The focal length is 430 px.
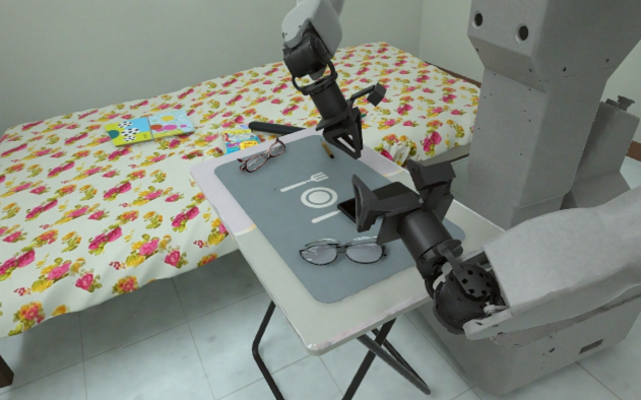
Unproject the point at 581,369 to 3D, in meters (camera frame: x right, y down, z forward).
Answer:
(0.713, 0.462, 1.182)

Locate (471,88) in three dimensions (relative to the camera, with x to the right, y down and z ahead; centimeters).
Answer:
(61.8, -45.5, 176.7)

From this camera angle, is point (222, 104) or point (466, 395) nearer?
point (466, 395)

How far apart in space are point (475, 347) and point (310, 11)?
85.0 centimetres

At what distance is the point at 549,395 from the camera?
3.688 ft

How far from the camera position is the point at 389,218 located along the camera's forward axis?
54.8cm

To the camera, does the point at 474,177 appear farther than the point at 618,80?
No

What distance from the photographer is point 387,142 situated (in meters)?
1.418

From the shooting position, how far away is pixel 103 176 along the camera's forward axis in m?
1.399

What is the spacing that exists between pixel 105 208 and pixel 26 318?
0.354m

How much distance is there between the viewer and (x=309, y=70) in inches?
31.45

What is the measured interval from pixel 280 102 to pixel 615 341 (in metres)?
1.383

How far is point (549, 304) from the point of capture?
0.443m

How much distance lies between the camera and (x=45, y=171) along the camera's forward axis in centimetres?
144.1

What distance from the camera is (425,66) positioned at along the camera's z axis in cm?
203.9

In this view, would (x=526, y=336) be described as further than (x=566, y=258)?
Yes

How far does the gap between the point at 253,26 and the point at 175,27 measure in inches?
17.65

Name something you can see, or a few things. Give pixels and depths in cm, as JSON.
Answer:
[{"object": "black framed glasses", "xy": [327, 252], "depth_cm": 71.0}, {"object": "red framed glasses", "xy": [255, 159], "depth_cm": 96.8}, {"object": "black cylinder", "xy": [262, 125], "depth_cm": 153.0}, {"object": "picture book", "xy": [171, 126], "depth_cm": 167.1}]
